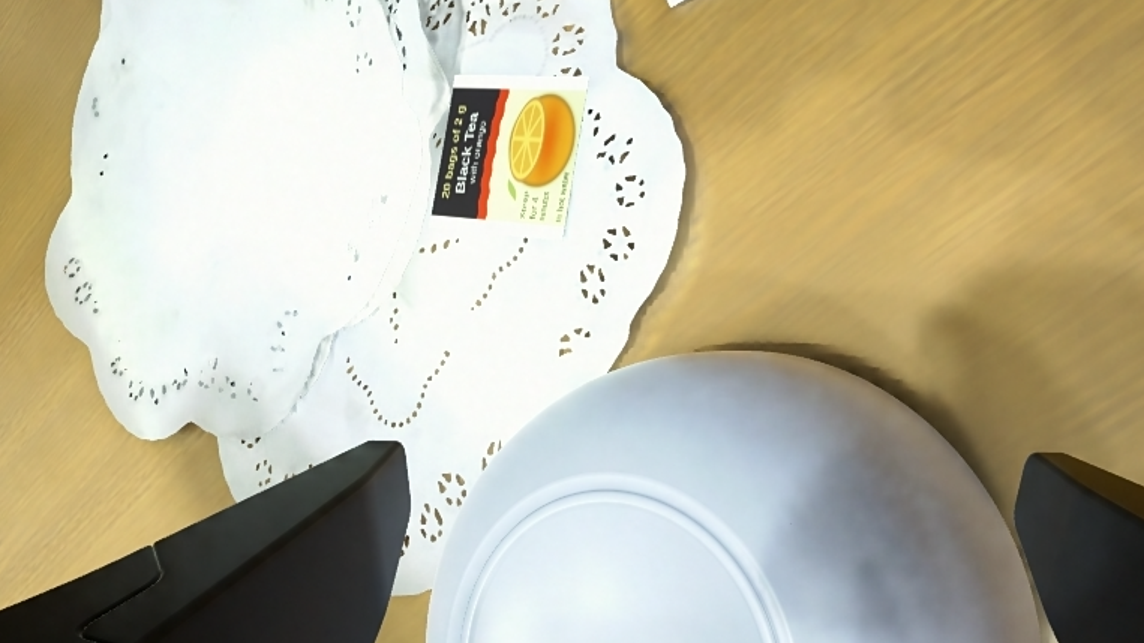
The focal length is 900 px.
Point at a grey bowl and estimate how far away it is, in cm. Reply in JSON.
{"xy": [681, 609], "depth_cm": 19.6}
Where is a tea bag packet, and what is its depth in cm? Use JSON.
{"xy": [530, 125], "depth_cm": 30.6}
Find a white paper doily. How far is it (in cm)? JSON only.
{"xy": [509, 370], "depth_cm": 30.7}
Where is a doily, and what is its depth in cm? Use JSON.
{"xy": [272, 104], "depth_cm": 37.5}
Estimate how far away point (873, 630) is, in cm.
18.3
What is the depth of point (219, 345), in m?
0.377
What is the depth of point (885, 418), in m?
0.220
